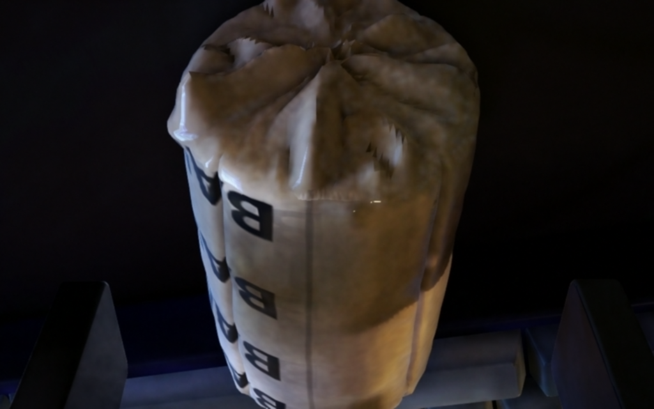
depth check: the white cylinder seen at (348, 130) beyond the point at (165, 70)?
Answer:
no
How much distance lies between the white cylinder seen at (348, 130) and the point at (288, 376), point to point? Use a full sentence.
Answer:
The estimated distance from the point at (288, 376) to the white cylinder seen at (348, 130) is 2.1 inches.
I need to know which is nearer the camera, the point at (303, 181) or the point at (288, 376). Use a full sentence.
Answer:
Out of the point at (303, 181) and the point at (288, 376), closest to the camera is the point at (303, 181).
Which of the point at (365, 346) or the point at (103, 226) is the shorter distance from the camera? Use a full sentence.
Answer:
Depth-wise, of the point at (365, 346) and the point at (103, 226), the nearer is the point at (365, 346).
